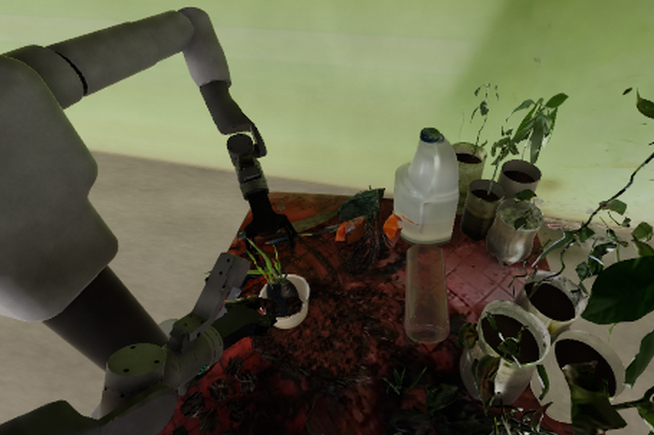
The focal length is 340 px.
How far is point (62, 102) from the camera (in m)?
0.543
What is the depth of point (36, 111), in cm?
47.0
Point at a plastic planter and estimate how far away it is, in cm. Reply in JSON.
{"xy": [549, 297], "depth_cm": 62.2}
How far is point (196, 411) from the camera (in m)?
0.583
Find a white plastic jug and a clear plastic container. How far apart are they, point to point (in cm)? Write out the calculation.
White plastic jug: pixel (413, 193), depth ≈ 77.0 cm
Clear plastic container: pixel (421, 256), depth ≈ 74.9 cm
Gap across the image ≈ 13.9 cm
Depth gap = 77.0 - 74.9 = 2.1 cm
Total distance = √(gap across the image² + depth gap²) = √(13.9² + 2.1²) = 14.1 cm
